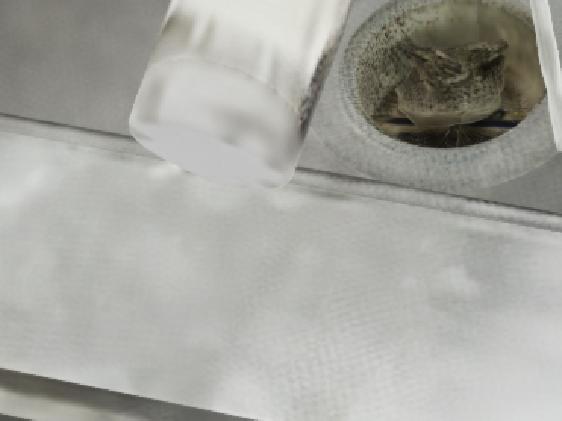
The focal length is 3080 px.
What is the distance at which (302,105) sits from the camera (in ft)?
1.86

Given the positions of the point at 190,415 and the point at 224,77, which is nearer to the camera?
the point at 224,77

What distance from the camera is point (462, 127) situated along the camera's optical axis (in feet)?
3.21

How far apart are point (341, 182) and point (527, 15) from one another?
19.5 cm

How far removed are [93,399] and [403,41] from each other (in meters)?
0.32

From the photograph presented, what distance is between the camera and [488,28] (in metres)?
0.98

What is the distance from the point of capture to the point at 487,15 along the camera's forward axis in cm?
97.8

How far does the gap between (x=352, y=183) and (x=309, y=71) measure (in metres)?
0.22

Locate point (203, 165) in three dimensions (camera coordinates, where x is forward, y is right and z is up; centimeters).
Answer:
(58.1, -1.5, 0.8)

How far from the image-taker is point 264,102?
56.2 cm

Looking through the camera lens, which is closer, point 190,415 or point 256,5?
point 256,5

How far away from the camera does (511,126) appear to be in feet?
3.20

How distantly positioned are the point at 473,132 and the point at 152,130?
0.41 metres

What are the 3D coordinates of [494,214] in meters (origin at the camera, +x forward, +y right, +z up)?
(0.778, 0.054, -0.001)

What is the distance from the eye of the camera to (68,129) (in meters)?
0.81

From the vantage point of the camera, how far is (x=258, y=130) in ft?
1.84

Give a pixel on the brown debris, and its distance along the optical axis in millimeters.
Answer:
[453,73], 966 millimeters

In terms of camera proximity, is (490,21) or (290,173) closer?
(290,173)

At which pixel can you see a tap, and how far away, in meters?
[267,76], 0.563 meters
